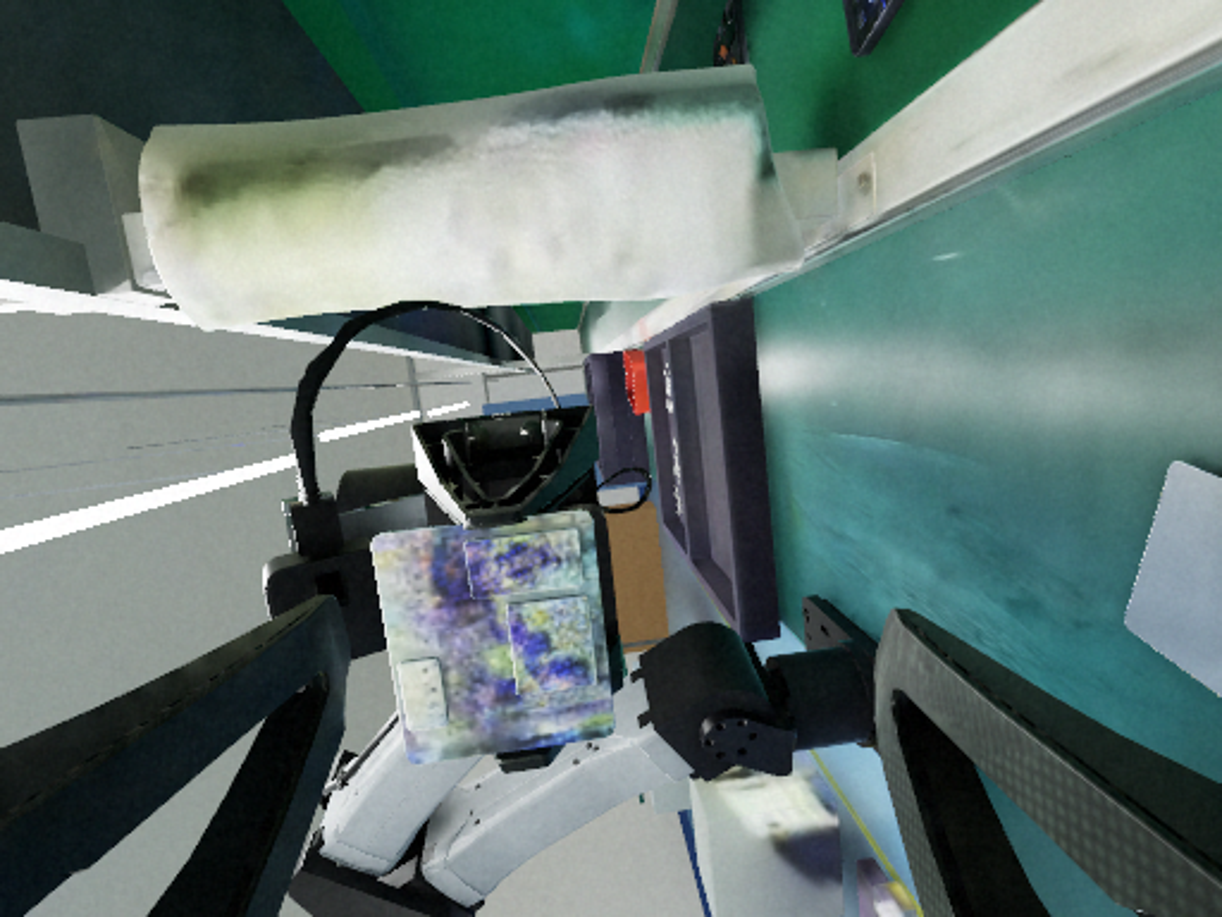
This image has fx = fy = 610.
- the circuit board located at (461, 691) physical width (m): 0.058
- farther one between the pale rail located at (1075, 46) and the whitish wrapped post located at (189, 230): whitish wrapped post
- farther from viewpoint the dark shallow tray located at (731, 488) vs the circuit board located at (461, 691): dark shallow tray
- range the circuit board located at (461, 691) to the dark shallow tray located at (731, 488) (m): 0.484
